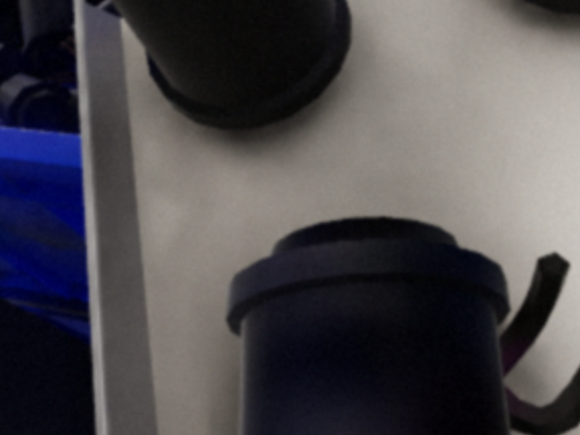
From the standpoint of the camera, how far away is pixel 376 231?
0.397ft

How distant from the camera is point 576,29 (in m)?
0.167

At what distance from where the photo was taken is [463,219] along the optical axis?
15.7 centimetres

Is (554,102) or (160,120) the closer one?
(554,102)

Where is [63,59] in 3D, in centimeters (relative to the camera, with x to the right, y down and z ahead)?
(-14.8, -10.4, 53.2)

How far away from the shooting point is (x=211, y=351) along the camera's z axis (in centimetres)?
16.0

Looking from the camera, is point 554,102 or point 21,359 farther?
point 21,359

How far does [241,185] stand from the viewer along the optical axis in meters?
0.173

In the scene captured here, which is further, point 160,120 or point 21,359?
point 21,359

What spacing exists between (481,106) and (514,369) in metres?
0.055

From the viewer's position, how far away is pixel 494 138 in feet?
0.531

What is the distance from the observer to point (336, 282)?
0.114 metres

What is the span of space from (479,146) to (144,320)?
7.6 cm

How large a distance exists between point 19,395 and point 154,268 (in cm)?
43.0

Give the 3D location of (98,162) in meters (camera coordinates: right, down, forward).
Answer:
(-0.041, -0.012, 0.174)

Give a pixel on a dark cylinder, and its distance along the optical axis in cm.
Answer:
(356,421), 10.6 cm

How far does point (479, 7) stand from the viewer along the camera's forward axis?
175mm
